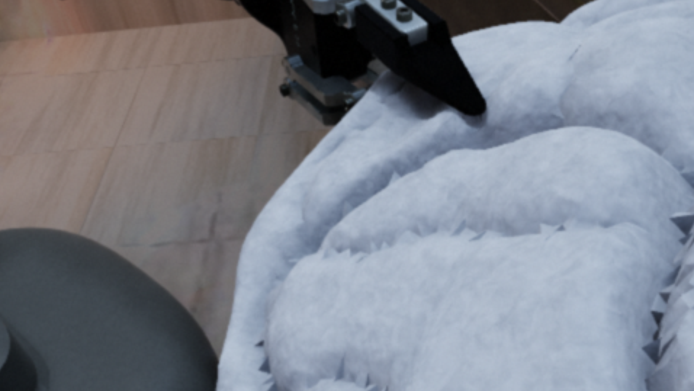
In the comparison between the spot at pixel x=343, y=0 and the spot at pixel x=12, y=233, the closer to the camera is the spot at pixel x=343, y=0.
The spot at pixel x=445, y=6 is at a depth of 21.6 inches.
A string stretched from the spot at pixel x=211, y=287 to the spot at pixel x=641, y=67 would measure 45.2 inches.
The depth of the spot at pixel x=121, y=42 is 77.9 inches.
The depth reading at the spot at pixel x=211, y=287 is 51.9 inches.
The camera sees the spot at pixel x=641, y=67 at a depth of 9.0 inches.
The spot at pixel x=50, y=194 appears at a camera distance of 61.4 inches.
